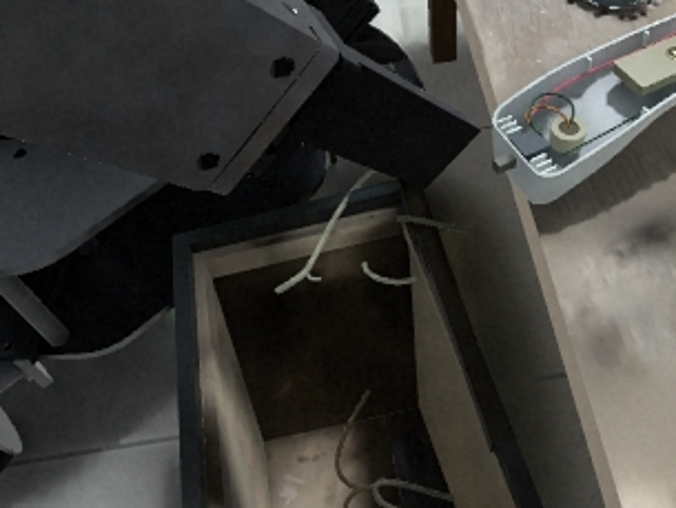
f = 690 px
[INFO] the spot at pixel x=475, y=438 depth: 56.1 centimetres
[INFO] depth reading for the spot at pixel x=260, y=207: 78.6 centimetres
[INFO] the spot at pixel x=49, y=185 / the spot at pixel x=475, y=438 distance: 42.7 centimetres
